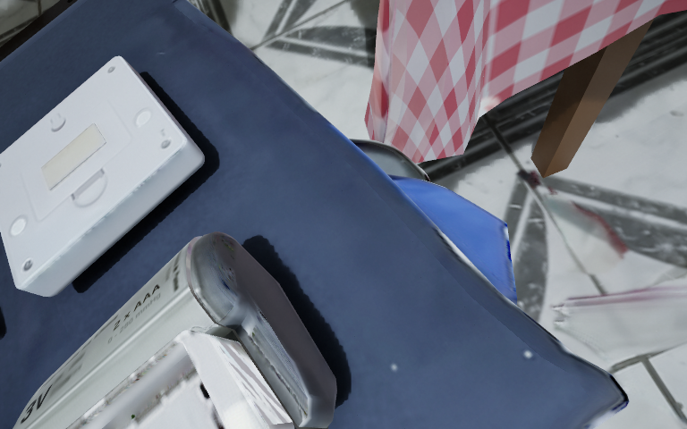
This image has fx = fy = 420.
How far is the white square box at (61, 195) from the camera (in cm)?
16.8
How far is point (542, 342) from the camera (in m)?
0.124
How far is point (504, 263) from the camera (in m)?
0.189
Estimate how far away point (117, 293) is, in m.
0.177
